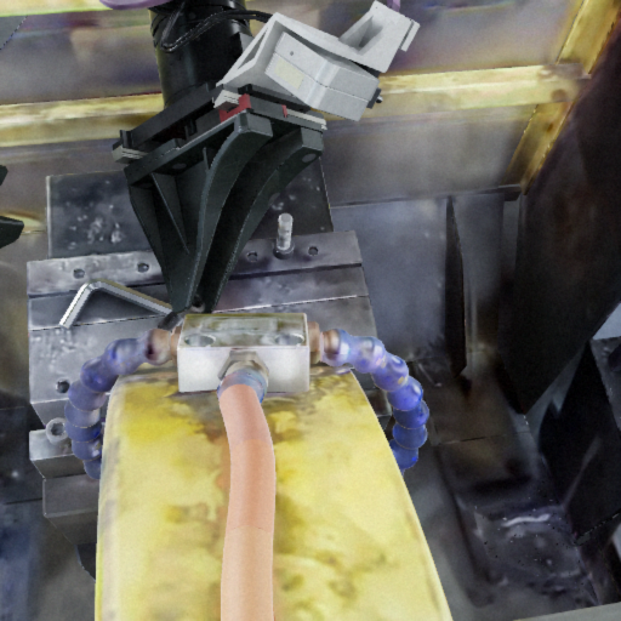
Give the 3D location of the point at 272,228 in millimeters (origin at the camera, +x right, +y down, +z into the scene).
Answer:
(-30, -63, 672)

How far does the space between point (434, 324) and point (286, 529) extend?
0.837 meters

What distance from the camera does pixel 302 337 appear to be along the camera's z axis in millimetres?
340

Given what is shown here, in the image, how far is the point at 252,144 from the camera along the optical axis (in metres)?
0.450

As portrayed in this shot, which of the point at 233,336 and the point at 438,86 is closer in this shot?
the point at 233,336

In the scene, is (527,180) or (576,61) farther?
(527,180)

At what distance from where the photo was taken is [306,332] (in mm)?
343

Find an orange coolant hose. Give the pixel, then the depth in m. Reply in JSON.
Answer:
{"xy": [255, 485], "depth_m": 0.257}

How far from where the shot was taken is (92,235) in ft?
2.152

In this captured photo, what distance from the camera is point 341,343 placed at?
352 mm

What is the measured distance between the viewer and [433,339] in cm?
109.5

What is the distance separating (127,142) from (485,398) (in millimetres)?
689

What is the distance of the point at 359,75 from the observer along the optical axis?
417 mm

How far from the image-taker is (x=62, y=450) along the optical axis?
0.564 m

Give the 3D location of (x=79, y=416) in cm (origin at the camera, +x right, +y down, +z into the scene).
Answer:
(-10.0, 4.6, 37.5)

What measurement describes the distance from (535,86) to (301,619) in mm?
711

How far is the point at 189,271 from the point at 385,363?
0.548ft

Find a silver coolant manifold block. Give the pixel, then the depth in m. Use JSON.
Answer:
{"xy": [254, 332], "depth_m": 0.343}

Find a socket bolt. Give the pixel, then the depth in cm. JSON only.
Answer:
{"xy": [285, 246], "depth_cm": 62.8}

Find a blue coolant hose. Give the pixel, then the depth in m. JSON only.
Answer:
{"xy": [368, 352], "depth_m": 0.356}

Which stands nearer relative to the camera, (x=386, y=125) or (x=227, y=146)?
(x=227, y=146)
